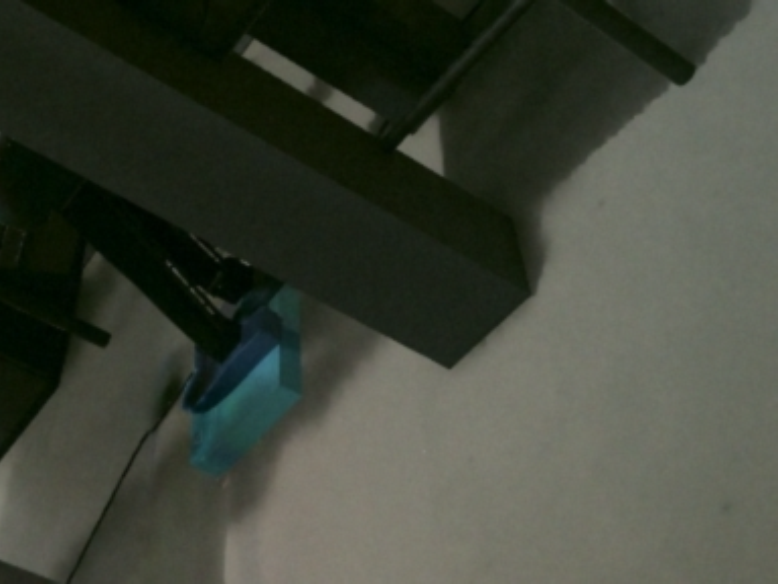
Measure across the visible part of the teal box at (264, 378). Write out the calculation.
Real size ≈ 26.6 cm
Edge pixels: (202, 471), (299, 328)
Size in the image = √((299 - 202)² + (471 - 328)²) = 173 px
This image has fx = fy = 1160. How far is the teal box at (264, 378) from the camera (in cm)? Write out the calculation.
Depth = focal length · real size / size in the image = 1160 · 26.6 / 173 = 178.4 cm
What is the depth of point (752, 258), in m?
1.010
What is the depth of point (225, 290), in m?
1.804
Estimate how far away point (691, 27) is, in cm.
124.2
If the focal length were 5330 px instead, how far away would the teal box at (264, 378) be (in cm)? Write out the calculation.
Depth = focal length · real size / size in the image = 5330 · 26.6 / 173 = 819.5 cm
